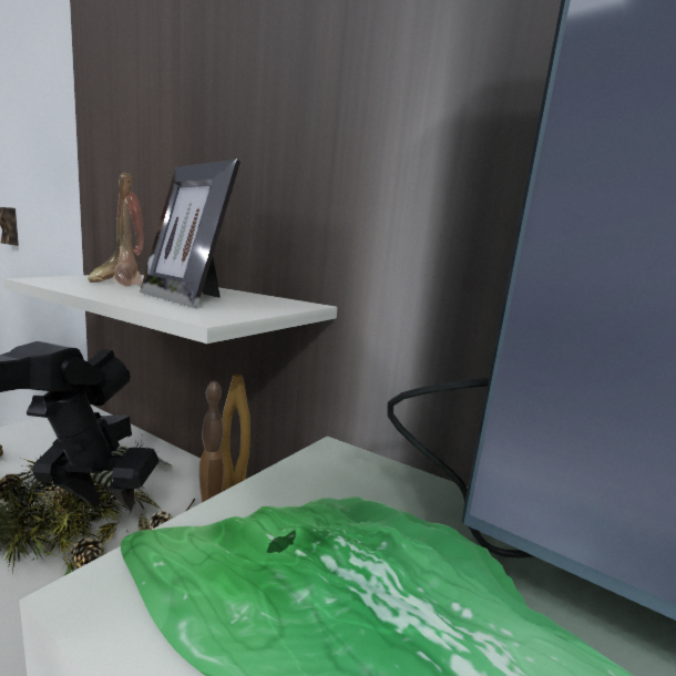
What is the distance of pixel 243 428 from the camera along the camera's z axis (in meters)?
0.83

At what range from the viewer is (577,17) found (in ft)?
1.37

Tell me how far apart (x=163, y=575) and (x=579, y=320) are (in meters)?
0.45

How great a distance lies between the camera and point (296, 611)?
0.41m

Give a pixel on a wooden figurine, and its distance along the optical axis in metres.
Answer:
[211, 429], 0.721 metres

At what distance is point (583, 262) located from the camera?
1.416 ft

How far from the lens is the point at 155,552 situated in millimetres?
461

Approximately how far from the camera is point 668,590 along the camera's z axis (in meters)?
0.42

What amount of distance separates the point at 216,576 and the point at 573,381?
368 mm

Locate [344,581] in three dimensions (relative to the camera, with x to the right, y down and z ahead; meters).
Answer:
(-0.001, 0.226, 0.430)

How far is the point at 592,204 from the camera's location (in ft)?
1.39

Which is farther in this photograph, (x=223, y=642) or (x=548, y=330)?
(x=548, y=330)

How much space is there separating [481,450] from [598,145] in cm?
27.9

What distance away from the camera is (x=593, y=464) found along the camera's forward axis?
44.3 centimetres

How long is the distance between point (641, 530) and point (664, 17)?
0.38 metres

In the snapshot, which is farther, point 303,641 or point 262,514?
point 262,514

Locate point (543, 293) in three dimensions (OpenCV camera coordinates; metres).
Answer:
(0.168, -0.035, 0.450)

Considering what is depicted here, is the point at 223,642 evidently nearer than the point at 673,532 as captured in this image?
Yes
